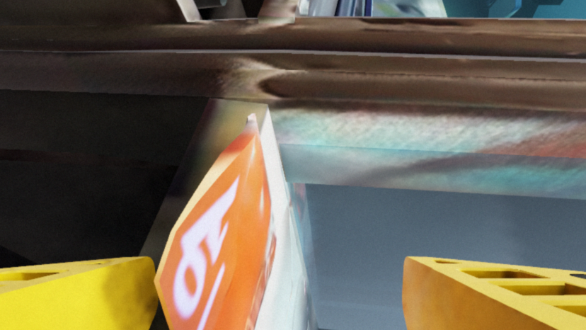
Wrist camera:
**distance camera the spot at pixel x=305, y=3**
7.8 inches

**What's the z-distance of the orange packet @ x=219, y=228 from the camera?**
3.1 inches

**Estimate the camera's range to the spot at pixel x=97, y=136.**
7.4 inches

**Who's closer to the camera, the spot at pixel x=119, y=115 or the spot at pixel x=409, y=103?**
the spot at pixel x=409, y=103

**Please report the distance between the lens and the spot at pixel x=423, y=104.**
4.8 inches

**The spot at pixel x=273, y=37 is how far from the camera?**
6.8 inches

